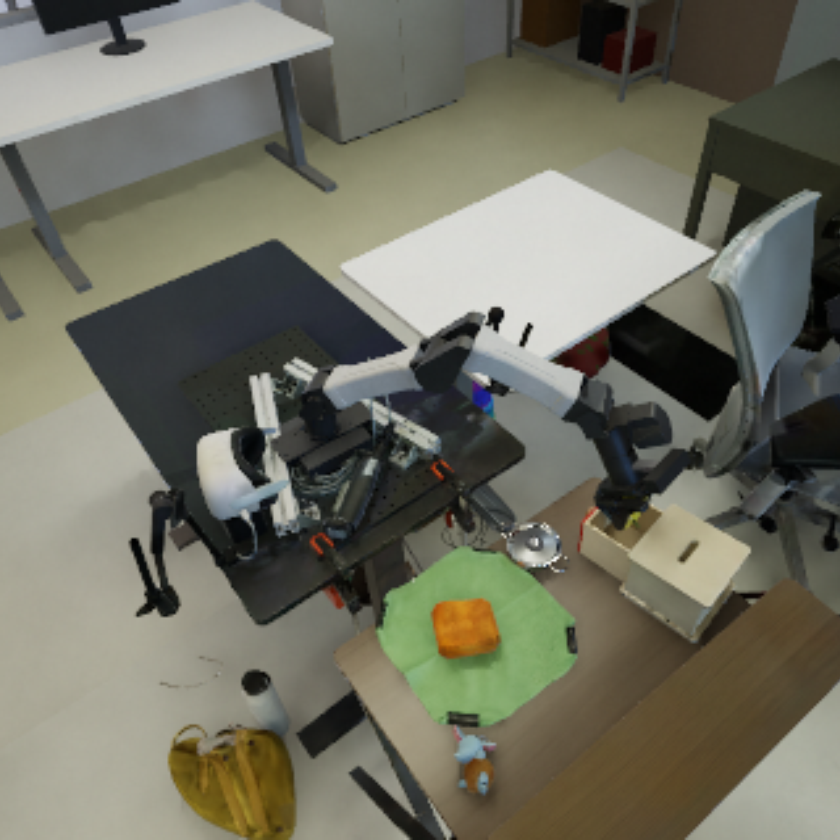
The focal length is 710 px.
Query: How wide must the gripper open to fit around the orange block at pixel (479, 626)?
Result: 4.1 inches
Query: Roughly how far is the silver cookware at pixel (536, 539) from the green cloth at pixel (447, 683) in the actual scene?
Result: 11.9 inches
